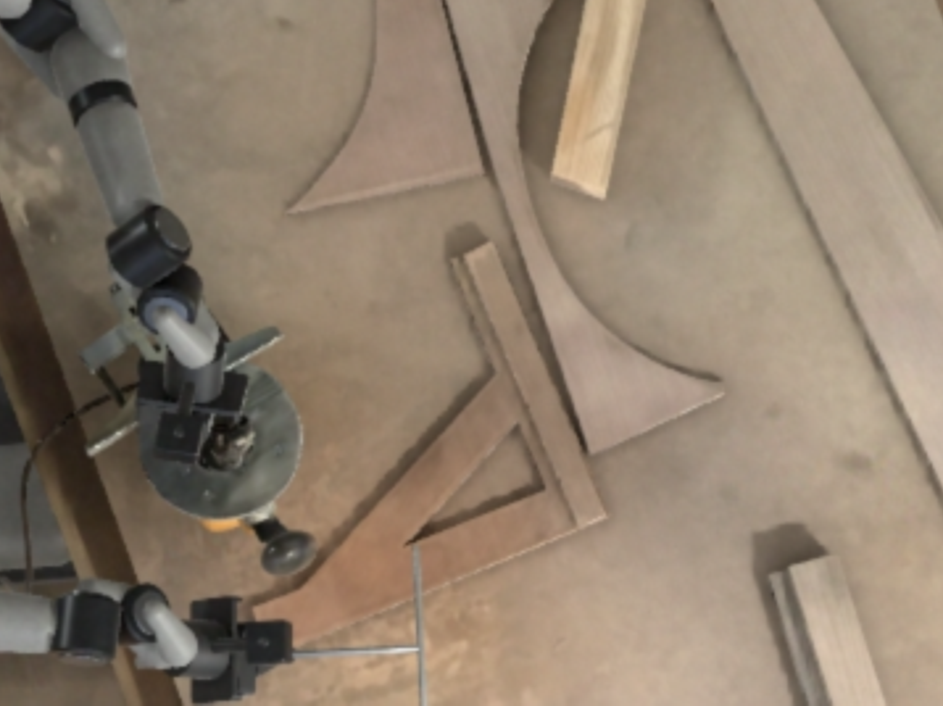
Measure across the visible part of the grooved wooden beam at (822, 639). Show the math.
Actual size ≈ 7.6 cm
Opposite edges: (790, 650), (861, 627)
Apparent size = sqrt((861 - 790)^2 + (650 - 627)^2) = 75 px
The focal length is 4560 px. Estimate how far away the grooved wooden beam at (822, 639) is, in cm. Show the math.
Distance from the camera = focal length * actual size / apparent size = 4560 * 7.6 / 75 = 462.1 cm
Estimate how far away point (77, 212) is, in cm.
478.8
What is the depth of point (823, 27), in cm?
483.4
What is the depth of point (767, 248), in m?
4.792
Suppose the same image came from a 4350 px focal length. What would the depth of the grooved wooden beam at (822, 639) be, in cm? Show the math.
Distance from the camera = focal length * actual size / apparent size = 4350 * 7.6 / 75 = 440.8 cm
